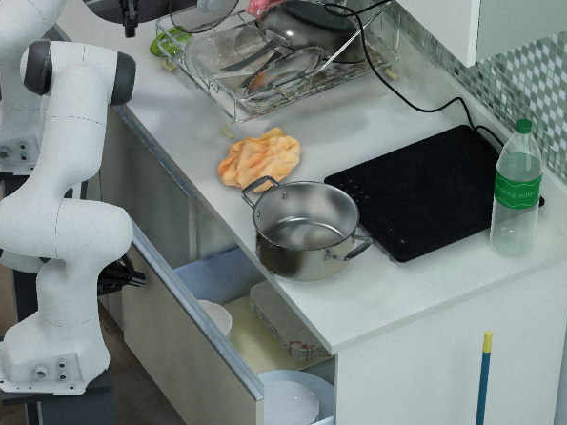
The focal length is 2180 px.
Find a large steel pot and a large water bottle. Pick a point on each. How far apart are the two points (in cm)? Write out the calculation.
Large steel pot: pixel (292, 233), depth ~ 444.2 cm
Large water bottle: pixel (516, 203), depth ~ 428.3 cm
Gap across the image ~ 44.3 cm
Depth gap = 444.2 - 428.3 = 15.9 cm
Total distance = sqrt(gap across the image**2 + depth gap**2) = sqrt(44.3**2 + 15.9**2) = 47.1 cm
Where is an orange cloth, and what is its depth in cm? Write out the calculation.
Position in the image: (245, 171)
Opposite edges: (219, 175), (299, 146)
Size in pixels = sqrt((299 - 219)**2 + (175 - 146)**2) = 85 px
Physical size ~ 18.4 cm
Distance from the camera = focal length * physical size / size in pixels = 2180 * 18.4 / 85 = 471.9 cm
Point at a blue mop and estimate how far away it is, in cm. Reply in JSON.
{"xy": [487, 341], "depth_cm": 422.2}
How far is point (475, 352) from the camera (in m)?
4.490
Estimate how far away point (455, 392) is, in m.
4.539
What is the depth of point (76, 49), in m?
4.040
